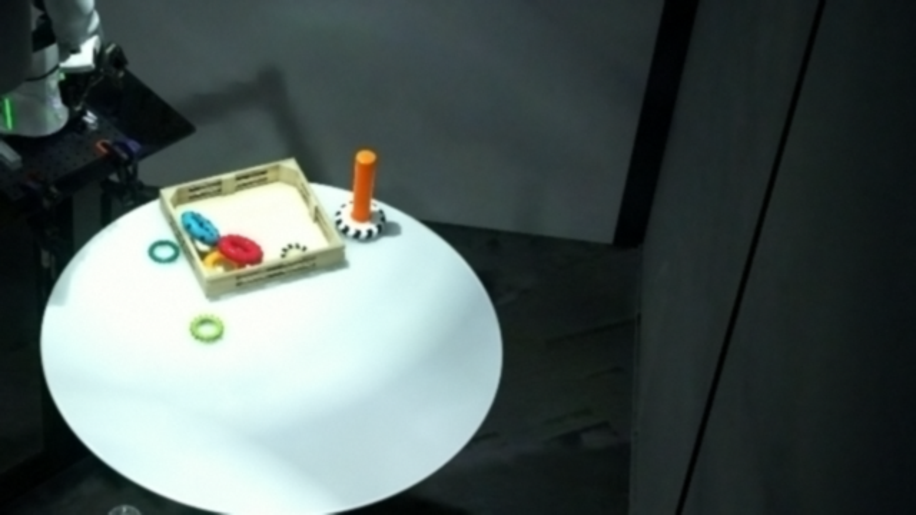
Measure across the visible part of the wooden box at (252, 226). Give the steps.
Actual span ≈ 31.0 cm
Opposite edges: (179, 245), (323, 208)
Span in the image = √((323 - 179)² + (245 - 208)²) = 149 px
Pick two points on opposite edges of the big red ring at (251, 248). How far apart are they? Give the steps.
Actual span ≈ 9.4 cm
Opposite edges: (217, 242), (261, 257)
Span in the image = √((261 - 217)² + (257 - 242)²) = 46 px
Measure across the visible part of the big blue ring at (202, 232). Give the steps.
Actual span ≈ 9.4 cm
Opposite edges: (184, 213), (217, 246)
Span in the image = √((217 - 184)² + (246 - 213)²) = 47 px
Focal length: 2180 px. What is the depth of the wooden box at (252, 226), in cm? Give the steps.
Distance from the camera = focal length · actual span / span in the image = 2180 · 31.0 / 149 = 453.6 cm
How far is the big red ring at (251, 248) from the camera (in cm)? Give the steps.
Distance from the camera = focal length · actual span / span in the image = 2180 · 9.4 / 46 = 445.5 cm
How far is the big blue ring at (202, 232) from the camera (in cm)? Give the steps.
Distance from the camera = focal length · actual span / span in the image = 2180 · 9.4 / 47 = 436.0 cm
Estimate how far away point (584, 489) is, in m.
5.51
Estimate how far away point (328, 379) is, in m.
4.24
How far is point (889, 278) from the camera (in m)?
2.89
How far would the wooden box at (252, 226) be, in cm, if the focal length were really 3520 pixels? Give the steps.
Distance from the camera = focal length · actual span / span in the image = 3520 · 31.0 / 149 = 732.3 cm
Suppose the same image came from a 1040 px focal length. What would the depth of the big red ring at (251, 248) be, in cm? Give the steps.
Distance from the camera = focal length · actual span / span in the image = 1040 · 9.4 / 46 = 212.5 cm
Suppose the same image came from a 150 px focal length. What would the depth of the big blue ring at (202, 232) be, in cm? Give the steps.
Distance from the camera = focal length · actual span / span in the image = 150 · 9.4 / 47 = 30.0 cm
